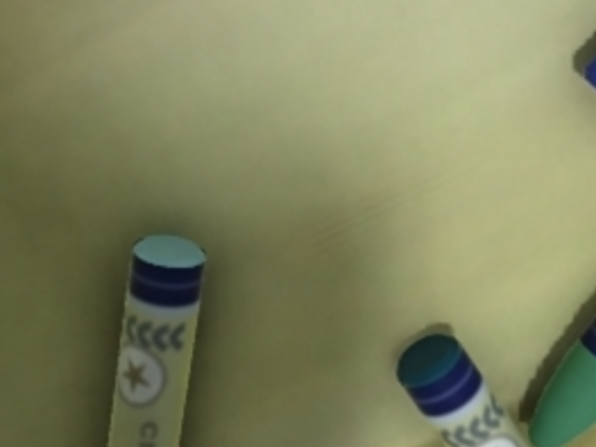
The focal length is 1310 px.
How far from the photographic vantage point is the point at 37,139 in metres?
0.18

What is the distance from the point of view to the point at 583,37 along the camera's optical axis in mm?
183

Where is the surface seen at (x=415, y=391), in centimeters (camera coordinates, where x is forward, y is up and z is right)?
(19.1, -2.4, 1.7)

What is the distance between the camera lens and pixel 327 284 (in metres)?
0.19

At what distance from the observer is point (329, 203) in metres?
0.19

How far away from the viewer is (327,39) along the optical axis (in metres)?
0.18

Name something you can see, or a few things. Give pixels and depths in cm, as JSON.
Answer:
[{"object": "light blue crayon", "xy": [166, 311], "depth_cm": 17.8}]

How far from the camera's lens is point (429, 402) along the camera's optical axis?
191 mm

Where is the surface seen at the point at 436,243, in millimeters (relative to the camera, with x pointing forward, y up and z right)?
(192, -3, 19)

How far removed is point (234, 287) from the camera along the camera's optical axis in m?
0.19

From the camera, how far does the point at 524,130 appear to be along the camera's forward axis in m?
0.19
